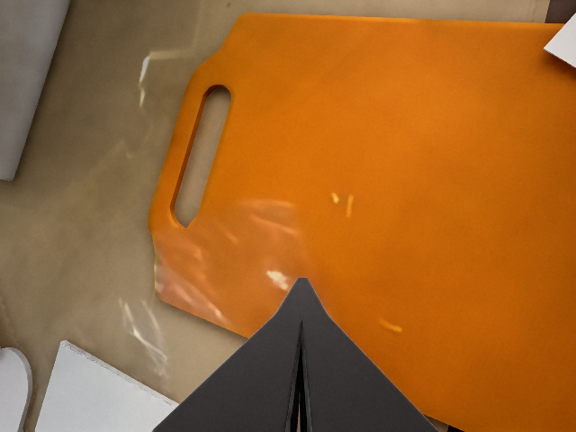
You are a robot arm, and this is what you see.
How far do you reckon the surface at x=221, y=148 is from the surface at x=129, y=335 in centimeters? 12
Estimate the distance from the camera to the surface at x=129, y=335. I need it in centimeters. 16
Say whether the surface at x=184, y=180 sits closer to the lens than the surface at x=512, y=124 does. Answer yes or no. no
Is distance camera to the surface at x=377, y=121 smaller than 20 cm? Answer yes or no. yes
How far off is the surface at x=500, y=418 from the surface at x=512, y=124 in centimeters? 12
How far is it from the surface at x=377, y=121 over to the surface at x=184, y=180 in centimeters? 11
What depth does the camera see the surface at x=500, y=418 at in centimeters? 10
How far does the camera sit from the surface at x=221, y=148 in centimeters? 15
